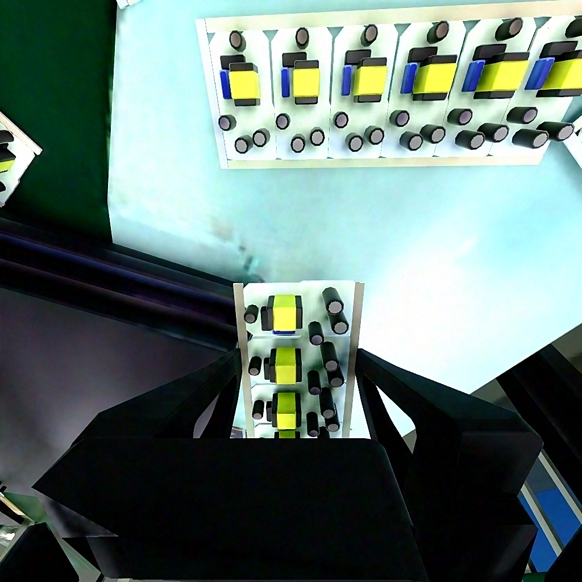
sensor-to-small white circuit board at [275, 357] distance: 12.5 cm.
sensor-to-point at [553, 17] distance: 10.9 cm.
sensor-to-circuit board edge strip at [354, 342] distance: 13.1 cm.
